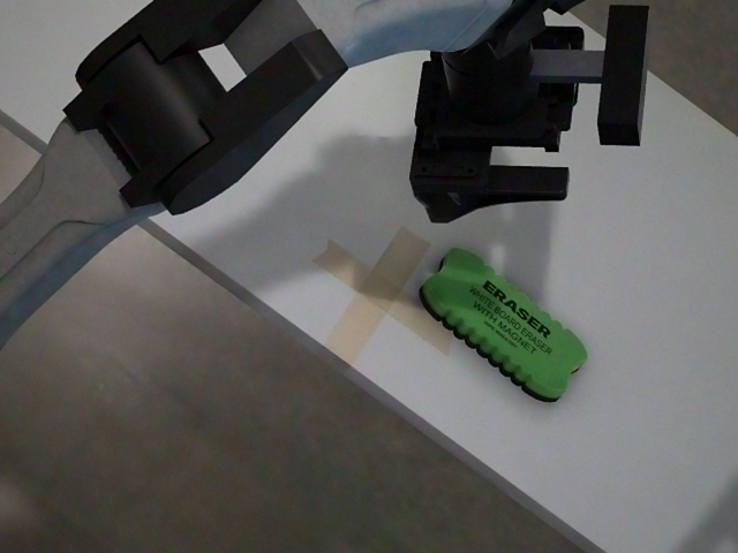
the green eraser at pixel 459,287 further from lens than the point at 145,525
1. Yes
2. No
2
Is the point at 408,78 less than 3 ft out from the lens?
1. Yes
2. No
2
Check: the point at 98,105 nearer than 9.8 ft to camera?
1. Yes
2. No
1
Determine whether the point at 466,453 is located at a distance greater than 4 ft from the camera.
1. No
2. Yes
2
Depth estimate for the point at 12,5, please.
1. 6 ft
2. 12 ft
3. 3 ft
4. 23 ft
1
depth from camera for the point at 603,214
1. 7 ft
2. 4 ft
1
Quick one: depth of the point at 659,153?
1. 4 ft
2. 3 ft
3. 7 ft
3
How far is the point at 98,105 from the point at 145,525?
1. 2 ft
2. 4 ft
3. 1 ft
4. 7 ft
2
